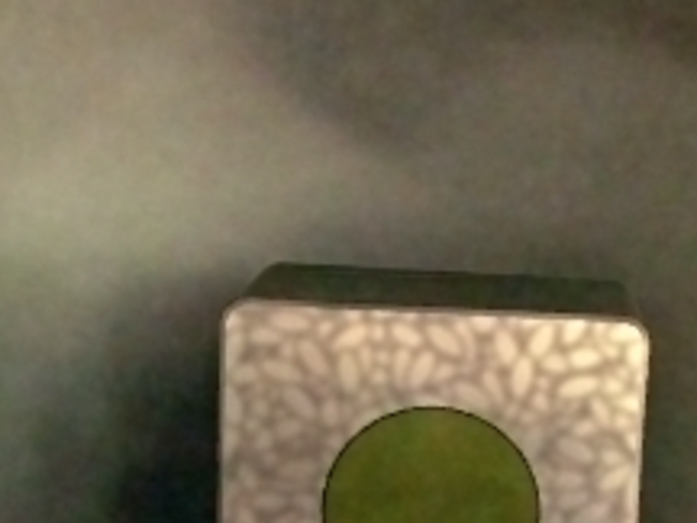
The distance between the lens and the surface at (201,369) is 16.4 cm.
A straight line from the surface at (201,369) to the speckled square block at (495,405) would be 3.7 cm long.
The z-distance from the camera to the surface at (646,166) is 15.5 cm.
The camera sees the speckled square block at (495,405) at a depth of 13.9 cm.
